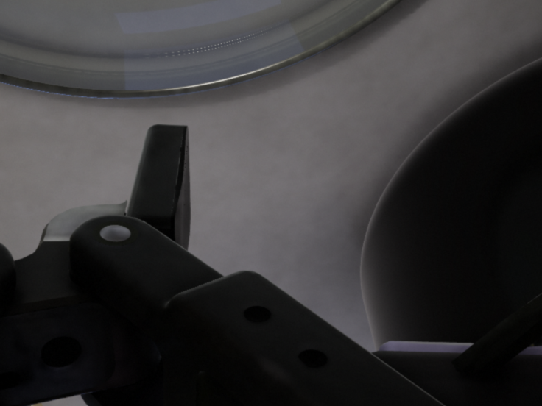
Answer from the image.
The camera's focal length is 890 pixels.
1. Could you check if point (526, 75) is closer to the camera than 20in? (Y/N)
Y
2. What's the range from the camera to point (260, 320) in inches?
approx. 3.6in
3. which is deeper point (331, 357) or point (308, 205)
point (308, 205)
